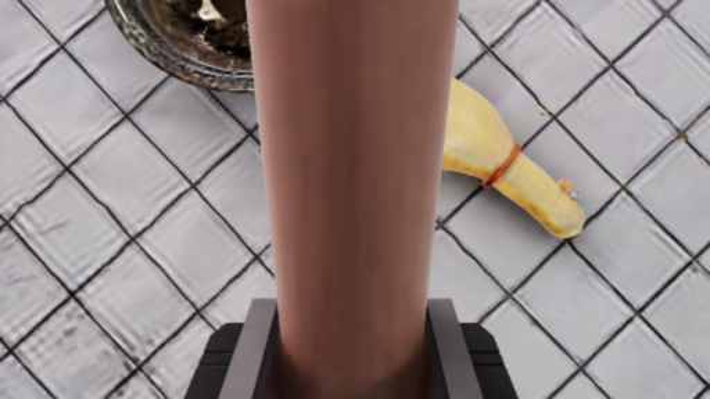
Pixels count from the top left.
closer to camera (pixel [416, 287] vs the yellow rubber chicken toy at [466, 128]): Pixel [416, 287].
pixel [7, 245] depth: 331 mm.
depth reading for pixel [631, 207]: 334 mm.
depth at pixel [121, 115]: 338 mm.
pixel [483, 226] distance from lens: 333 mm.
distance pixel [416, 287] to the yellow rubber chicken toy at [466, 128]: 208 mm.
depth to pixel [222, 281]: 331 mm.
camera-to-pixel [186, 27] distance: 331 mm.
